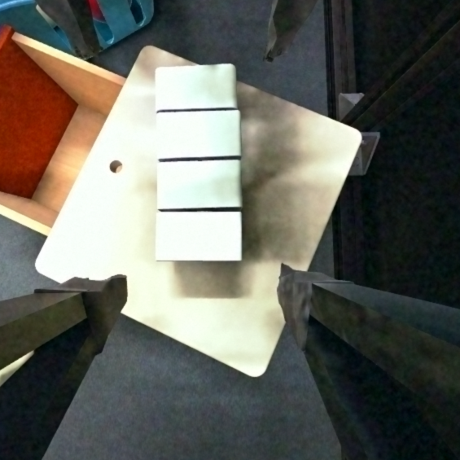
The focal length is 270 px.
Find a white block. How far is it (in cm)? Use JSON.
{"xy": [174, 85], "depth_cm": 11.8}
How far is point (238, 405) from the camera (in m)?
0.243
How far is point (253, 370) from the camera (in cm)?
14.3
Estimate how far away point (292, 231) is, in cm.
14.9
